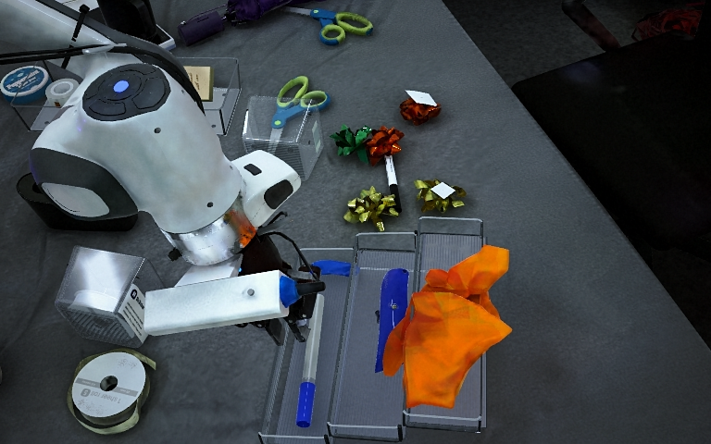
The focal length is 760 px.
- the surface at (540,91) observed depth: 1.589 m
- lens-to-orange cloth at (430,352) distance: 0.734 m
- estimated depth of the red gift bow at (376,144): 1.083 m
- the orange cloth at (430,352) / the clear plastic container at (111,315) distance: 0.361 m
